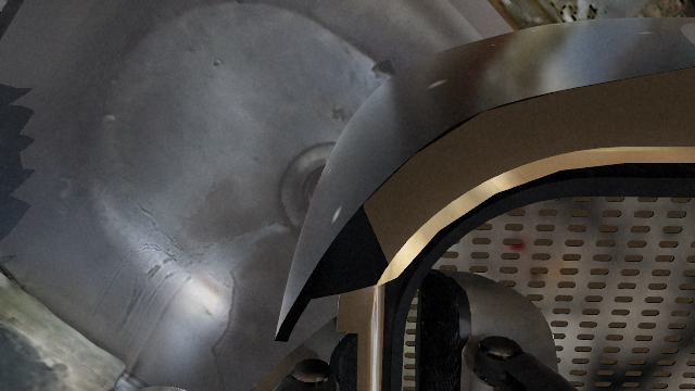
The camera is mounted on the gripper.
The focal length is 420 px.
(1) sideways offset the spot at 496,51 vs gripper
Measure in cm. Round it.
Solution: Best guess: 4 centimeters right.
(2) Need to align with the spot at 623,256: what's my horizontal and vertical correction? Measure in cm. Round it.
Solution: Shift 12 centimeters right and 0 centimeters up.
(3) Compute the x-y correction (gripper frame, no approach) needed to point the gripper at the spot at 669,382. Measure in cm. Round it.
Solution: Shift it 16 centimeters right and 7 centimeters down.
(4) Along the gripper frame's vertical axis, how far is the spot at 496,51 from where the gripper points? Measure in cm. Round it.
Solution: You need 9 centimeters up.
(5) How far off is the spot at 623,256 from whoever took this picture? Measure in cm. Round it.
Solution: 20 centimeters, roughly.
